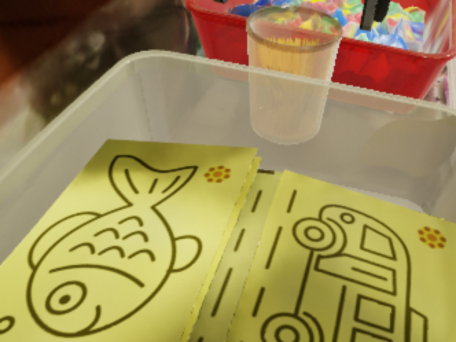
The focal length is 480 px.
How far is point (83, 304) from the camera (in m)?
0.169
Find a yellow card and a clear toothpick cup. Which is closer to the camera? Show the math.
Yellow card: pixel (257, 160), depth ~ 23.5 cm
Clear toothpick cup: pixel (276, 22), depth ~ 31.8 cm
Comparison: 23.5 < 31.8
Answer: yellow card
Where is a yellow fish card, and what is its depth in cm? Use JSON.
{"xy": [132, 246], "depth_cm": 18.9}
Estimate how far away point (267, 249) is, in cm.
19.4
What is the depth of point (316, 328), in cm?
16.9
